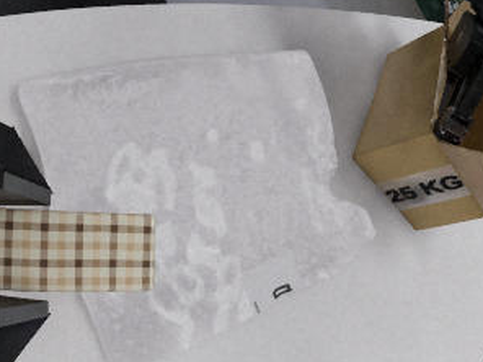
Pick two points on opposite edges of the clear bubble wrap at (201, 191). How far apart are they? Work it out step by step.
True span ≈ 21.1 cm
Edges: (153, 59), (248, 319)
Apparent span = √((248 − 153)² + (319 − 59)²) = 277 px
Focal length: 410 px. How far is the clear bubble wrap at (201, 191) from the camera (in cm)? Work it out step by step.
Distance = focal length × true span / apparent span = 410 × 21.1 / 277 = 31.2 cm
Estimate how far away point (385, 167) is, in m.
0.41
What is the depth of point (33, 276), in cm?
13.9
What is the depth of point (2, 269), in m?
0.13
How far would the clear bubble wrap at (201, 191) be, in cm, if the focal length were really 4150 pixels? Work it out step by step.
Distance = focal length × true span / apparent span = 4150 × 21.1 / 277 = 316.1 cm
